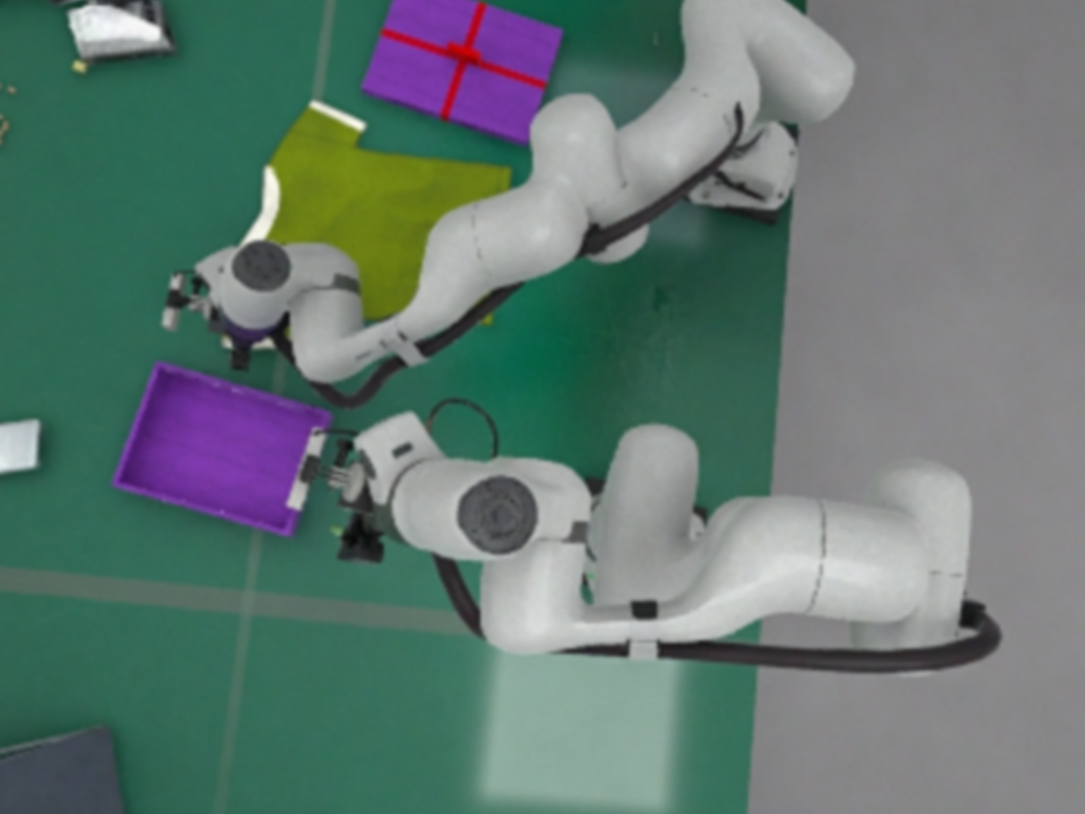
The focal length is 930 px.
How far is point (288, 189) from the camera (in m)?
1.528
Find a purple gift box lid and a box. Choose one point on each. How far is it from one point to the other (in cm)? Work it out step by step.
Purple gift box lid: pixel (487, 64), depth ≈ 157.3 cm
Box: pixel (189, 448), depth ≈ 146.1 cm
Difference across the image ≈ 79.7 cm
Depth difference = 157.3 − 146.1 = 11.2 cm
Straight-line distance = √(difference across the image² + depth difference²) = √(79.7² + 11.2²) = 80.5 cm
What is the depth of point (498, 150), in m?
1.577
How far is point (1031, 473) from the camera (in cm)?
239.3
